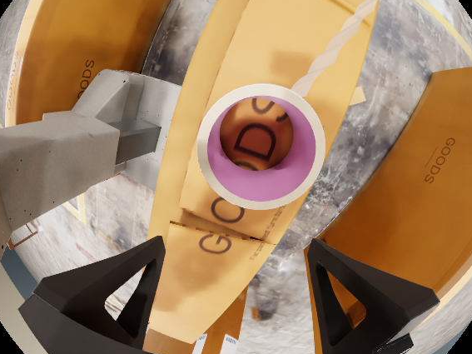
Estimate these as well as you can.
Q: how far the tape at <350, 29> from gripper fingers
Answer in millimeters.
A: 203
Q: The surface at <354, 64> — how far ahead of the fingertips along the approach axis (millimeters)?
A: 131
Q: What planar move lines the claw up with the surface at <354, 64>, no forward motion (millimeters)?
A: right by 139, up by 137
